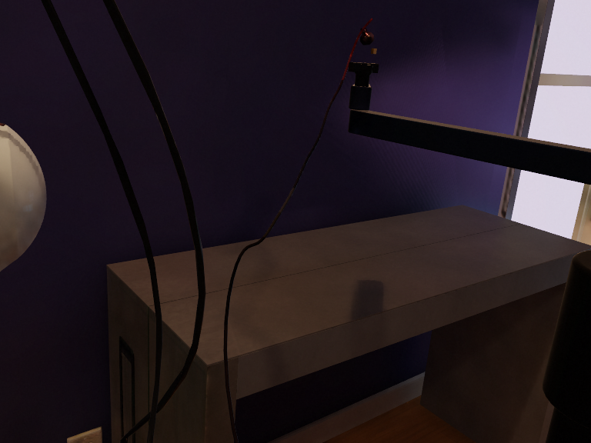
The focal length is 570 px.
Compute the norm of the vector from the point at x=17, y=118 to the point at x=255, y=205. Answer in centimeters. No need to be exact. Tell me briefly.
I'd say 58 cm.
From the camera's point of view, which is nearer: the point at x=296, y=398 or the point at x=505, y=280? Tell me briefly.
The point at x=505, y=280, it seems.
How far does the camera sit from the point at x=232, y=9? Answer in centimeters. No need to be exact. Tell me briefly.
It's about 122 cm away.
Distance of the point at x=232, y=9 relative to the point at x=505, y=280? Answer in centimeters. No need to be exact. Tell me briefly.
Around 87 cm, point to point.
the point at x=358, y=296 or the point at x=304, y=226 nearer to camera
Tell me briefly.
Going with the point at x=358, y=296.
